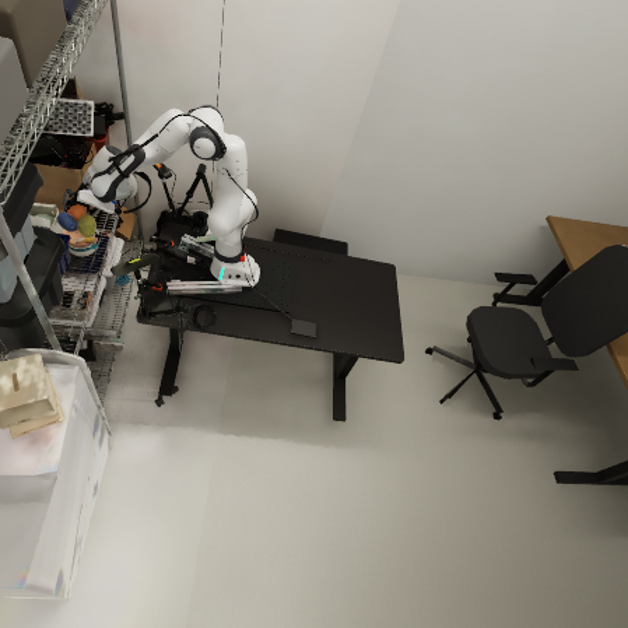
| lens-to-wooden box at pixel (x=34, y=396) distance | 1.26m |
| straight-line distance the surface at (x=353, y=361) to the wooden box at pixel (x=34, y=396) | 1.66m |
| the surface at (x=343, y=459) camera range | 2.50m |
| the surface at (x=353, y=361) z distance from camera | 2.54m |
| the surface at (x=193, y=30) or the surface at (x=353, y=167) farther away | the surface at (x=353, y=167) |
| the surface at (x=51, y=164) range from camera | 2.00m |
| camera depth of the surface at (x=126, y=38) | 2.09m |
